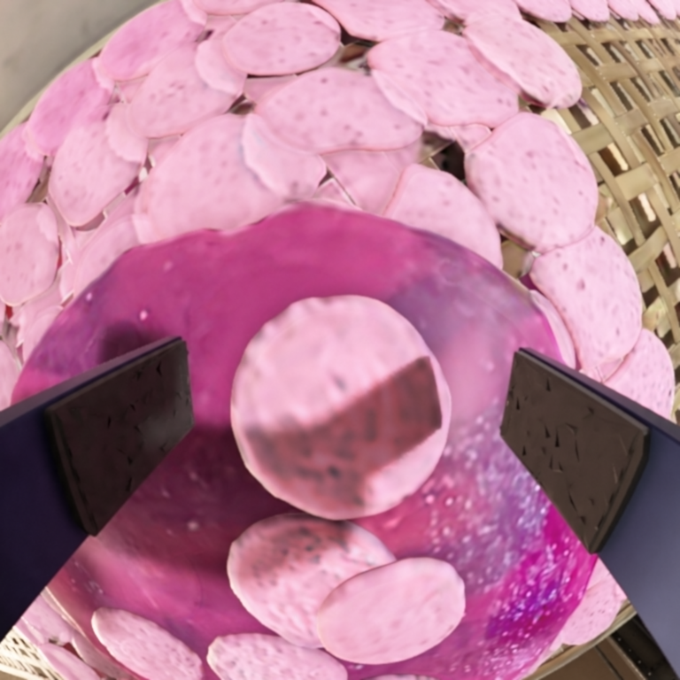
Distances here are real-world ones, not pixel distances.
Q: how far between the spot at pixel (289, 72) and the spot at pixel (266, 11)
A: ~5.8cm.
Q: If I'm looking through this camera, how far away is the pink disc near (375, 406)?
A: ~11.9cm.
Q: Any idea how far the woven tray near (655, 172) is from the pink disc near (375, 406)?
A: ~24.7cm.
